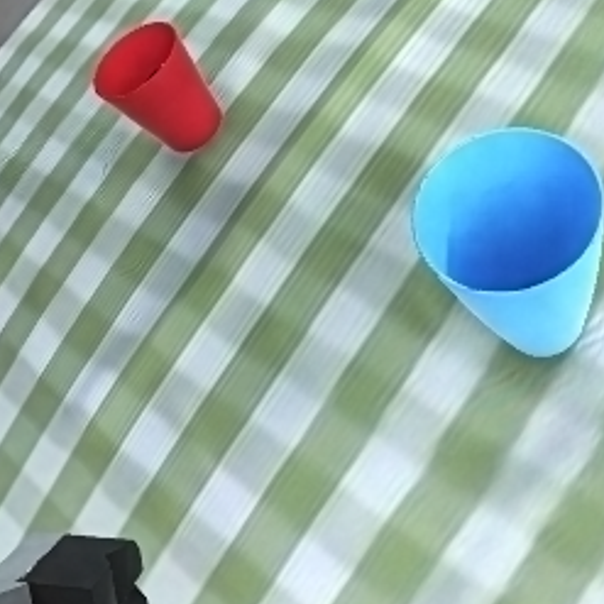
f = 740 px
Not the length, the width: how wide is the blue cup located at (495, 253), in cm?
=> Something like 8.4cm.
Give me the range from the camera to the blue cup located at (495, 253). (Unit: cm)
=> 35.0cm.
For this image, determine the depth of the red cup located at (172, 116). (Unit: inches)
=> Estimated at 17.9in.
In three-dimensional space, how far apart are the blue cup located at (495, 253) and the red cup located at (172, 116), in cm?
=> roughly 24.7cm
